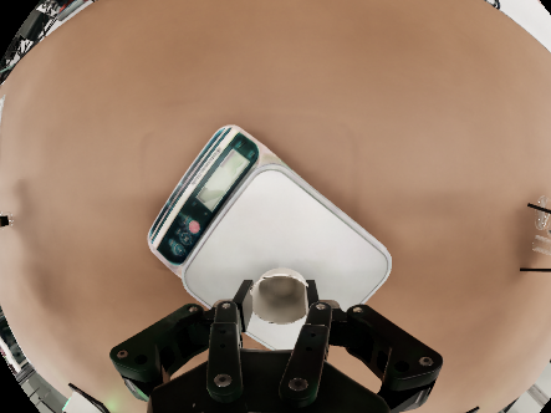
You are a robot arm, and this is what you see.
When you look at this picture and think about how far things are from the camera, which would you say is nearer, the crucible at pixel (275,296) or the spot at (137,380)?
the spot at (137,380)
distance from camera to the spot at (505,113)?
169 millimeters
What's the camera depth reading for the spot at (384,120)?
190 millimeters
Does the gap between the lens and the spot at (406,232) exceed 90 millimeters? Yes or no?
yes
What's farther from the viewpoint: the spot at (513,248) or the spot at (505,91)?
the spot at (513,248)
